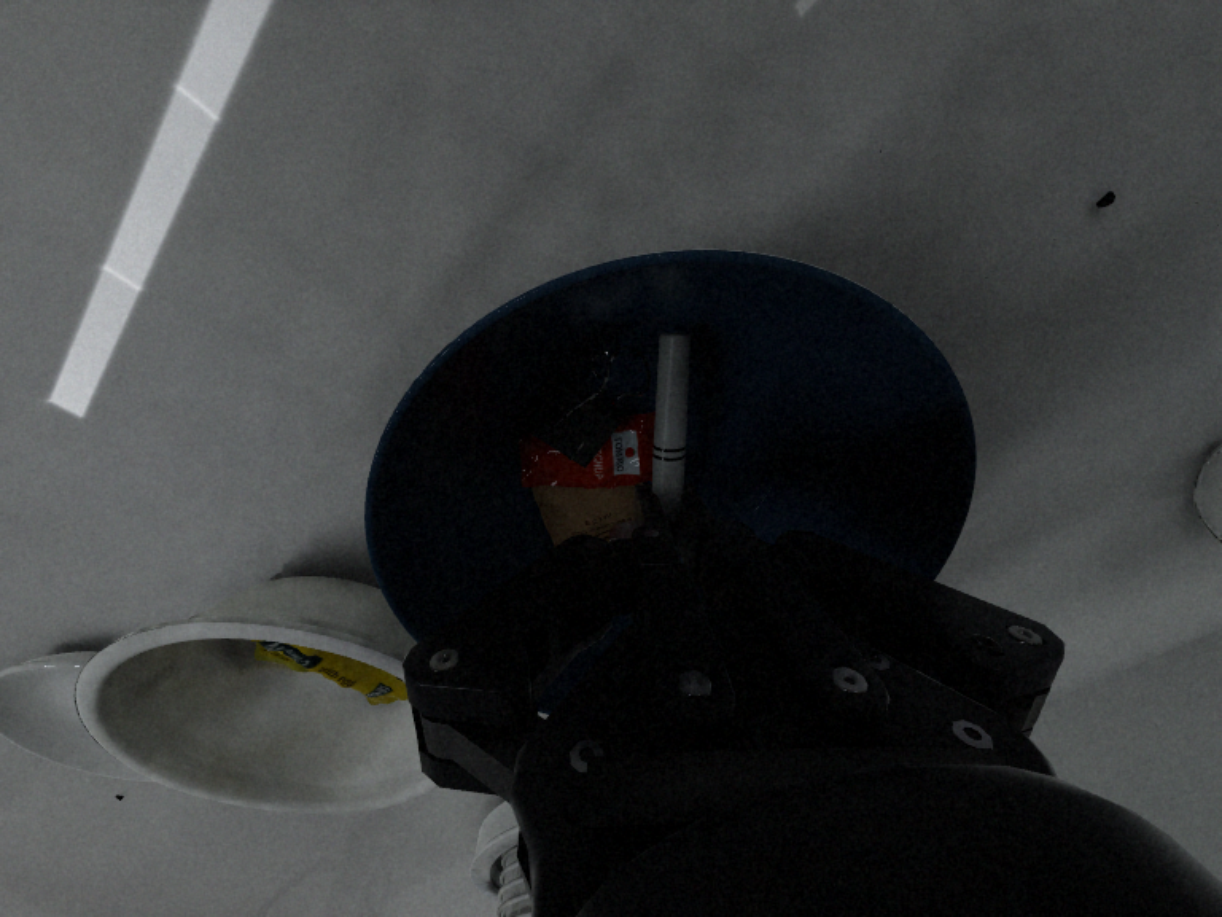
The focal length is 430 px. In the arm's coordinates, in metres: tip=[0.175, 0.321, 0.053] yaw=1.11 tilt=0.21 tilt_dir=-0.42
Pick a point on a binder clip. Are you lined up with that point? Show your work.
Binder clip: at (544, 421)
Where the gripper would land: (655, 478)
Error right in the image ≈ -0.046 m
Error up in the image ≈ 0.033 m
Image right, in the arm's axes = (cos(yaw), sin(yaw)) = (cos(1.11), sin(1.11)) = (0.445, 0.896)
Image up, in the arm's axes = (-sin(yaw), cos(yaw)) = (-0.896, 0.445)
Move = error right * image right + error up * image up = -0.046 * (0.445, 0.896) + 0.033 * (-0.896, 0.445) = (-0.050, -0.027) m
Target = tip + move = (0.175, 0.321) + (-0.050, -0.027) = (0.125, 0.294) m
Length of the move = sqrt((-0.050)^2 + (-0.027)^2) = 0.057 m
Lined up (within 0.02 m)? 0.057 >= 0.02, so no
